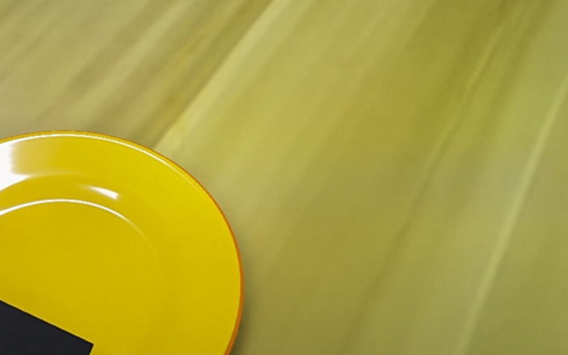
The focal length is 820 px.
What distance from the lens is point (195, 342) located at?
0.314 metres

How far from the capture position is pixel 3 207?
1.123ft

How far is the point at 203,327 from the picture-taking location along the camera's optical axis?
31.8cm

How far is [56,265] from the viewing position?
13.05 inches

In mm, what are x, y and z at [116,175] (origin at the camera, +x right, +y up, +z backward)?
(-72, 1, -354)

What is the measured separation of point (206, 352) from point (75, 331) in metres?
0.052

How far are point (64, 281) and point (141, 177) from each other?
5.6cm

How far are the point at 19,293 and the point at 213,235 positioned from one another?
0.263ft

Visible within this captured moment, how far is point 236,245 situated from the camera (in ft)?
1.110

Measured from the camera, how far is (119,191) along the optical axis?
351 mm

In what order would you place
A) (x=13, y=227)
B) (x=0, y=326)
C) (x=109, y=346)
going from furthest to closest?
1. (x=13, y=227)
2. (x=109, y=346)
3. (x=0, y=326)

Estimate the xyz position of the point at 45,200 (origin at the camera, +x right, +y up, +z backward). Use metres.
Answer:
(-0.101, -0.010, -0.348)

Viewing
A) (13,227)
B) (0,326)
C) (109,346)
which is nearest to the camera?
(0,326)

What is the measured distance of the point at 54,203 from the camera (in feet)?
1.141

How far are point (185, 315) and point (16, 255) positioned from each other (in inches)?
2.92

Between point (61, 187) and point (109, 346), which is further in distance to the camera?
point (61, 187)

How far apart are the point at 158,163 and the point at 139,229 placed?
0.030 m

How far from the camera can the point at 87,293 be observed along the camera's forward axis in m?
0.326

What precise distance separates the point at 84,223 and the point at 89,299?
1.41 inches

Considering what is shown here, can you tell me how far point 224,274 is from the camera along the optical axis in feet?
1.084

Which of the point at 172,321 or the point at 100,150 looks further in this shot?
the point at 100,150

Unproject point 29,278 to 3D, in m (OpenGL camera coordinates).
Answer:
(-0.102, -0.040, -0.327)

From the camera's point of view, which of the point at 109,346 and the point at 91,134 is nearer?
the point at 109,346
